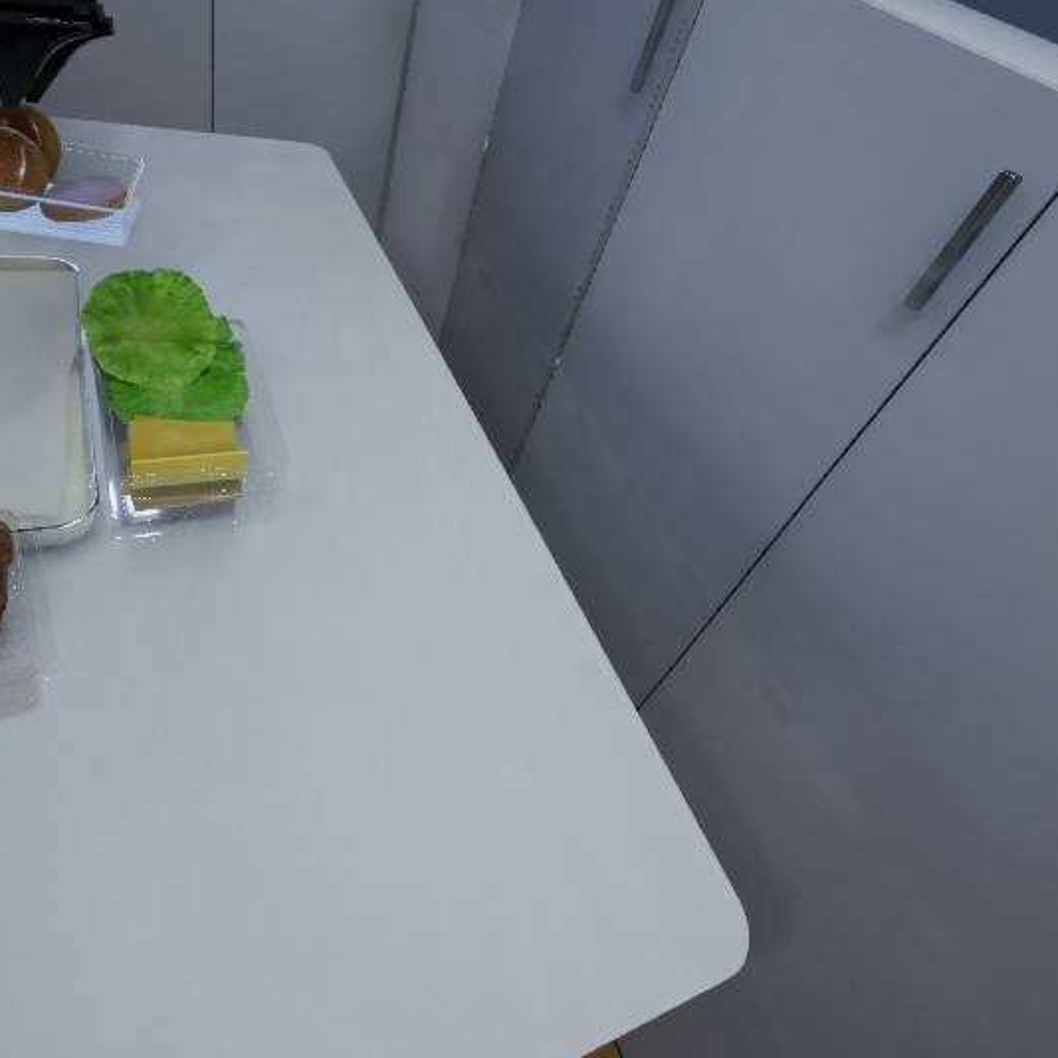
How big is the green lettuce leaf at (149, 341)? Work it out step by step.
True size ≈ 9.9 cm
Edges: (141, 269), (155, 389)
Size in the image = √((155 - 141)² + (389 - 269)²) = 121 px
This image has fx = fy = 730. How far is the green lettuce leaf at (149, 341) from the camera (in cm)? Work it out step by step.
Distance from the camera = focal length · true size / size in the image = 730 · 9.9 / 121 = 59.7 cm
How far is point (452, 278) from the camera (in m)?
1.361
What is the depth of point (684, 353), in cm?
82.8
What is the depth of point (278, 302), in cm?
83.0
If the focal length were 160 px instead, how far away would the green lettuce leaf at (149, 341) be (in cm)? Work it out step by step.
Distance from the camera = focal length · true size / size in the image = 160 · 9.9 / 121 = 13.1 cm
